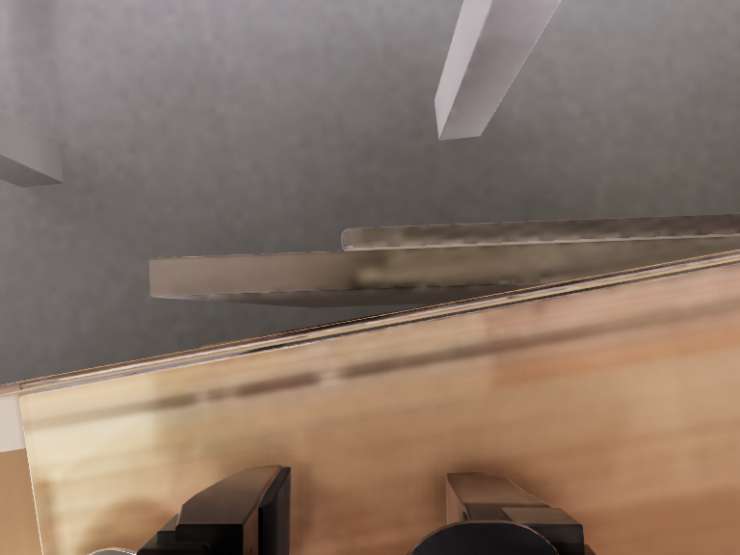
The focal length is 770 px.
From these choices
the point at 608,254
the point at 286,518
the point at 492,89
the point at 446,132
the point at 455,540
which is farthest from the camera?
the point at 446,132

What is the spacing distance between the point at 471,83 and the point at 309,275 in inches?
15.95

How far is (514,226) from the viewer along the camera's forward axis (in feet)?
0.600

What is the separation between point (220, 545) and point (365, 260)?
0.085 meters

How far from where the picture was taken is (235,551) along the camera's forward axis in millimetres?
122

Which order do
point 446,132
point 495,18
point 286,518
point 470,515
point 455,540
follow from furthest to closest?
point 446,132 → point 495,18 → point 286,518 → point 470,515 → point 455,540

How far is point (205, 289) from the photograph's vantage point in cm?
18.9

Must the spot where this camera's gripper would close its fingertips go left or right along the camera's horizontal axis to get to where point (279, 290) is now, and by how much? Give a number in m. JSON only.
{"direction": "left", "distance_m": 0.022}

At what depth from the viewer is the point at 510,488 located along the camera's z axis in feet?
0.515

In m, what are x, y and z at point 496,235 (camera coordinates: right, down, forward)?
(0.030, -0.010, 0.183)

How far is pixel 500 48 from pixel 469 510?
40.5cm

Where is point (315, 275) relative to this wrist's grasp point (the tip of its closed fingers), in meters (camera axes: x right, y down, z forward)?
(-0.013, -0.056, 0.019)

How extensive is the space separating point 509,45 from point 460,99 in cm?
11.3

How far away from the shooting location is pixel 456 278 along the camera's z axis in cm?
18.9

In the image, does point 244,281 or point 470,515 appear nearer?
point 470,515

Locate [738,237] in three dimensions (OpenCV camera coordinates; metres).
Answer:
(0.091, -0.010, 0.188)

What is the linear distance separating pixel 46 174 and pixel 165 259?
1.864ft

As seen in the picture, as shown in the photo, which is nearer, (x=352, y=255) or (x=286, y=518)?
(x=286, y=518)

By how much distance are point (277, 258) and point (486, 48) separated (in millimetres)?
343

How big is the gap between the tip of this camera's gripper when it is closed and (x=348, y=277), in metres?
0.058

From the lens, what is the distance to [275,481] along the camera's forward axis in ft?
0.503

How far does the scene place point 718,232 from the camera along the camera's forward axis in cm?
18.3

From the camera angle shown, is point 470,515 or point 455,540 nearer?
point 455,540

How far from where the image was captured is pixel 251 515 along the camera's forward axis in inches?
5.00

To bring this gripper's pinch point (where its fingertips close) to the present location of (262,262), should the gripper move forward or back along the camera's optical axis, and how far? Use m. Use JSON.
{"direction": "forward", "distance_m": 0.019}

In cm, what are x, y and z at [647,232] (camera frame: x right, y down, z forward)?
(6.6, -1.1, 18.2)

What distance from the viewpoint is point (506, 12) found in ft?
1.410
